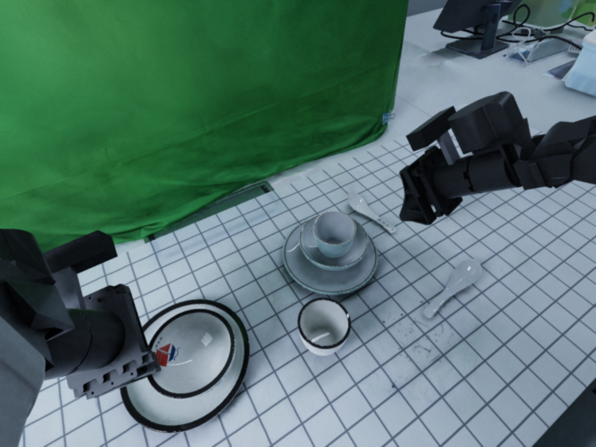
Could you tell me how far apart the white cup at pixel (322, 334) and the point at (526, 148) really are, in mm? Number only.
381
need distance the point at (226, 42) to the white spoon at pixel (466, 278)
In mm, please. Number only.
596
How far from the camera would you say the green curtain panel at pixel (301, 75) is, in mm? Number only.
628
